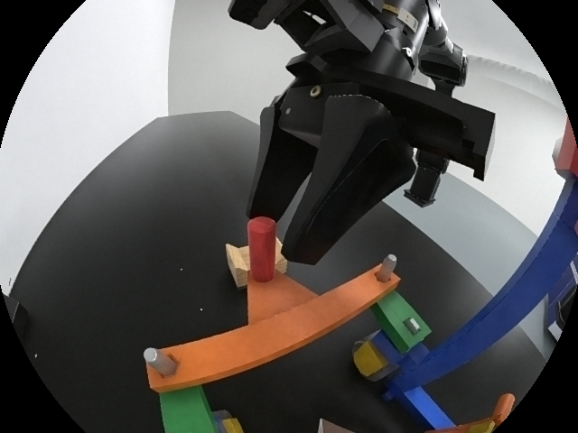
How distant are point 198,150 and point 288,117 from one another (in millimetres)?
597

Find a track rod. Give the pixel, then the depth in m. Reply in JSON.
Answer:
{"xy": [272, 325], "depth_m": 0.094}

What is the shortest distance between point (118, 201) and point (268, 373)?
40.4cm

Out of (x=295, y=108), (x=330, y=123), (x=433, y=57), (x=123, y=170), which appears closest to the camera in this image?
(x=330, y=123)

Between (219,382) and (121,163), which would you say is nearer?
(219,382)

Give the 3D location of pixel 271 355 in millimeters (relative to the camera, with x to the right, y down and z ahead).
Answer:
(-8, 66, 81)

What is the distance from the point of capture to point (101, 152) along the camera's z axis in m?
0.503

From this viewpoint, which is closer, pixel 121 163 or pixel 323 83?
pixel 323 83

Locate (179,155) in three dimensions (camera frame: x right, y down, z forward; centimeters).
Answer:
(-33.6, -18.7, 54.6)

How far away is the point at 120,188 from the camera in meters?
0.353

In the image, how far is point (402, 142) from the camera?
0.228 ft

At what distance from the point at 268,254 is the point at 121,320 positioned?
7.14 inches

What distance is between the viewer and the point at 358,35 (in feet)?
0.204

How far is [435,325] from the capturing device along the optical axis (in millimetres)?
170

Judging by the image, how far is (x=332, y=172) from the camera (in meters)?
0.074

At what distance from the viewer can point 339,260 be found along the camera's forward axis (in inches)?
10.01

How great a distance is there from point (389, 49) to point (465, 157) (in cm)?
6.9

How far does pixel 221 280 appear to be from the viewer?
20.8cm
